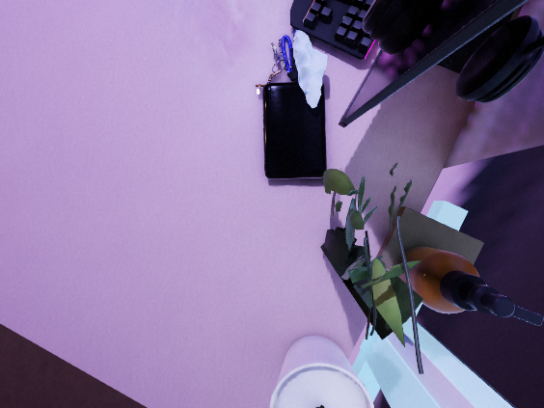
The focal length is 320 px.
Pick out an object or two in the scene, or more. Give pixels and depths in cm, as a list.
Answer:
- orange bottle (452, 275): 39.7 cm
- white crumpled tissue (304, 60): 51.5 cm
- black headphones (519, 47): 23.6 cm

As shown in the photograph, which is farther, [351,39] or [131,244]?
[131,244]

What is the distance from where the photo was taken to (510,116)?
411 mm

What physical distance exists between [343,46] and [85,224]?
1.850ft

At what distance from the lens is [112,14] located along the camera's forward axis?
0.582m

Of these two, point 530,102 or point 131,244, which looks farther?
point 131,244

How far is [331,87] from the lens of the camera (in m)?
0.553

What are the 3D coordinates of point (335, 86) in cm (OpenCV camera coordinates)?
(11.0, -20.6, 55.2)

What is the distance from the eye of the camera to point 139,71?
0.578 m

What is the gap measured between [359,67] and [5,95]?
0.674 meters

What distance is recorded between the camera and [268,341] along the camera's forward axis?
1.843ft

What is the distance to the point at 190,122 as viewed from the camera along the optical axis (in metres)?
0.571

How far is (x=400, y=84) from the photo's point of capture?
266 mm

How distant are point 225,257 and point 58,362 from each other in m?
1.327

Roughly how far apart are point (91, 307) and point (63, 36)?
519 mm

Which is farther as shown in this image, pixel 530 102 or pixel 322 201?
pixel 322 201

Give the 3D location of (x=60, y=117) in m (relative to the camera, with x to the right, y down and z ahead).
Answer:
(-0.405, -0.166, 0.590)

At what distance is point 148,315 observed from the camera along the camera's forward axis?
0.578 metres
